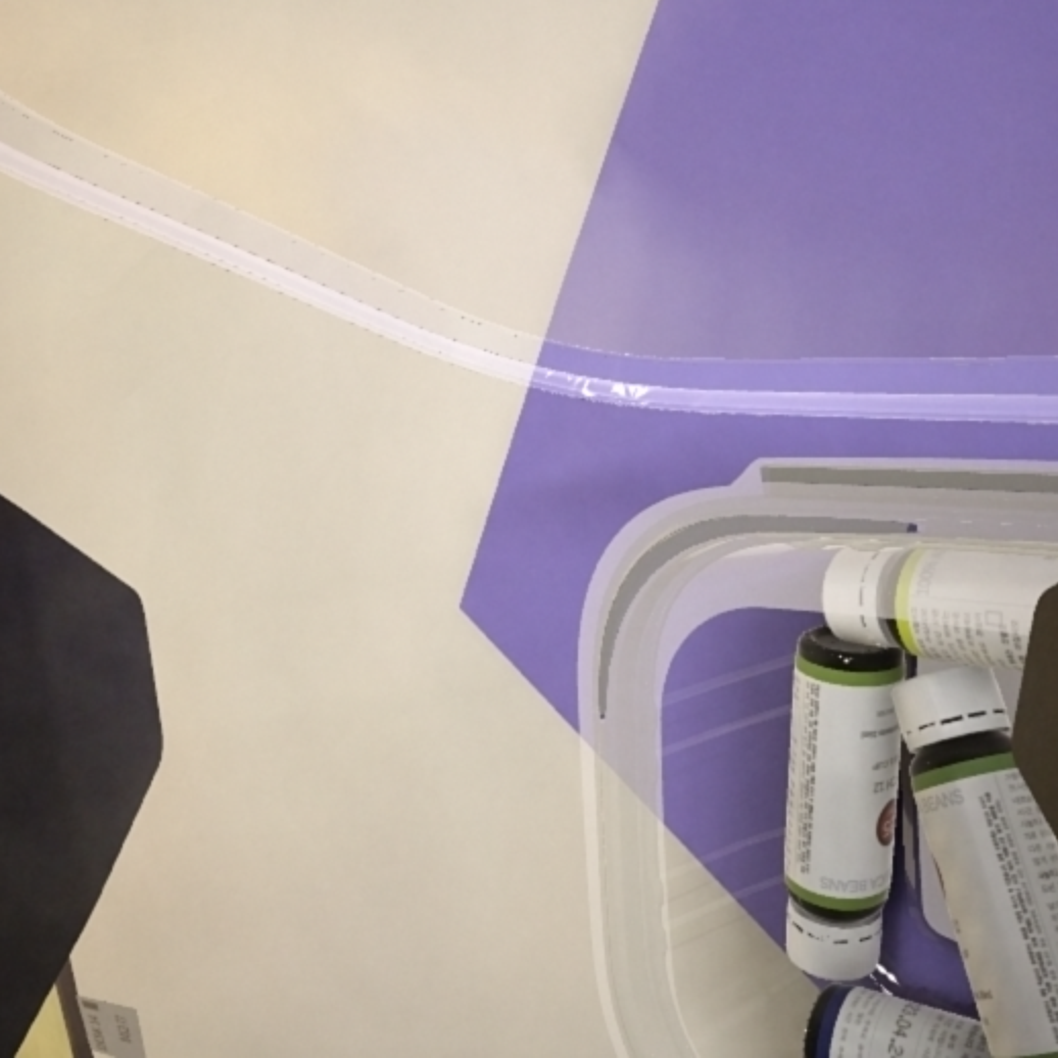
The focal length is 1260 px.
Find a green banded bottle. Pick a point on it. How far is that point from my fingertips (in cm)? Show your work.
Where the fingertips would meet: pixel (585, 666), depth ≈ 7.7 cm
Green banded bottle: pixel (836, 787), depth ≈ 27.4 cm
Ahead = object depth - fingertip depth = 27.4 - 7.7 = 19.7 cm
Right of the fingertips ≈ 6.1 cm
Down from the fingertips ≈ 5.7 cm
Straight-line distance = √(ahead² + right² + down²) = √(19.7² + 6.1² + 5.7²) = 21.4 cm
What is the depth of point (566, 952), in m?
0.392
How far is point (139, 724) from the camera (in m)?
0.074
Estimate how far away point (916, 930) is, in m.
0.294
